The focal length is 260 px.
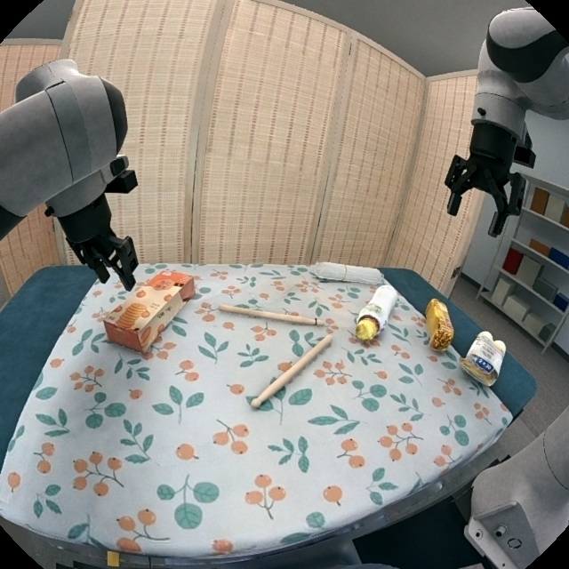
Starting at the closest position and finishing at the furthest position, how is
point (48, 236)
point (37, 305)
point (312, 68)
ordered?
point (37, 305), point (312, 68), point (48, 236)

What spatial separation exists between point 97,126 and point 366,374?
1.728 feet

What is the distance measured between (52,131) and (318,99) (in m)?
0.90

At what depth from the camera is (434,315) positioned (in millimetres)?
596

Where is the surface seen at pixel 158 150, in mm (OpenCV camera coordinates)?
(-383, -407, 643)

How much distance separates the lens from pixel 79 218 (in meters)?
0.23

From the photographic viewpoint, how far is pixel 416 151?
1.03 meters

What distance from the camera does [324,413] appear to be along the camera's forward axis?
365 mm

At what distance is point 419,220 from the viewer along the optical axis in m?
1.06

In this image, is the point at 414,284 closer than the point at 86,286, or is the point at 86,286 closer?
the point at 86,286

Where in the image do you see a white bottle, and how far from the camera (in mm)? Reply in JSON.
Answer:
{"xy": [380, 316], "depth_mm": 533}

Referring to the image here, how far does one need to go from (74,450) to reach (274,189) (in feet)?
2.96

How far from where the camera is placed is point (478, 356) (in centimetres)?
44.8

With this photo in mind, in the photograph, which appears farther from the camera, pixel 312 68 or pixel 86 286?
pixel 312 68

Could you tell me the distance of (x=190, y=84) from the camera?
22.59 inches

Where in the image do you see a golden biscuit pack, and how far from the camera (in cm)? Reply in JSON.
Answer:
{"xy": [436, 320], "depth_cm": 56.4}

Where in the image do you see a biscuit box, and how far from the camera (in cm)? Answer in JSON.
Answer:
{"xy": [154, 313], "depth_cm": 43.6}

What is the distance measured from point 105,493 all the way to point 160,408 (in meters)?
0.16

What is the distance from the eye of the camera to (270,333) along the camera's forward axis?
1.723ft

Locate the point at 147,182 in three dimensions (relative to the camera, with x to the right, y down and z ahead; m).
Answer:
(-0.427, -0.317, 0.677)

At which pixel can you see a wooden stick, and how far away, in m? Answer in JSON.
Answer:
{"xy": [252, 312], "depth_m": 0.560}
